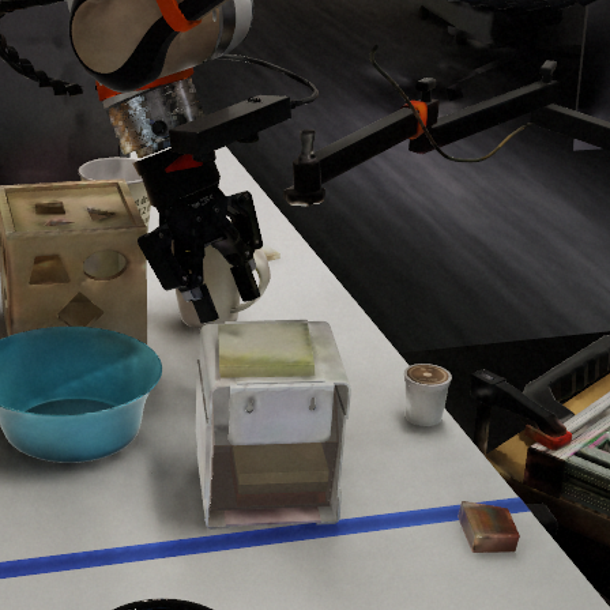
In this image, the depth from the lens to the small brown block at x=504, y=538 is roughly 1138 mm.
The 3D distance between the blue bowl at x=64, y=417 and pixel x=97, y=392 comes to 160 mm.
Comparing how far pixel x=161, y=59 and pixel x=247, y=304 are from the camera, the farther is pixel x=247, y=304.
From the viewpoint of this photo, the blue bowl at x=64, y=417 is 1185 mm away.
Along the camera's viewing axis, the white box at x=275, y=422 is 1111 mm out.
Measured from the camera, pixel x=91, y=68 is 1202 mm away.
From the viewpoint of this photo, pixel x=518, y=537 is 1139 mm away.
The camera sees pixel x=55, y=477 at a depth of 1215 mm.
